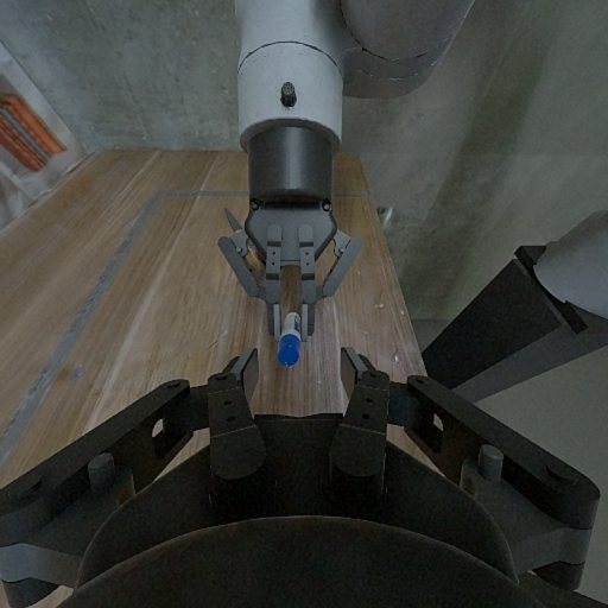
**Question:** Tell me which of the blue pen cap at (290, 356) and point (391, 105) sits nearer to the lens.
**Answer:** the blue pen cap at (290, 356)

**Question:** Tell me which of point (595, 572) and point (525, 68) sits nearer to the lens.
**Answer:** point (525, 68)

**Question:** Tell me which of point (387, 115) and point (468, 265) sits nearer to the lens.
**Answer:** point (387, 115)

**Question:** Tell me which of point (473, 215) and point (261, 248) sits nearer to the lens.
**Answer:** point (261, 248)

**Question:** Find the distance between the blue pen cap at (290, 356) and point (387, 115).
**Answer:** roughly 71.9 cm

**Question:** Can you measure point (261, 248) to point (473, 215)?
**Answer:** roughly 93.2 cm

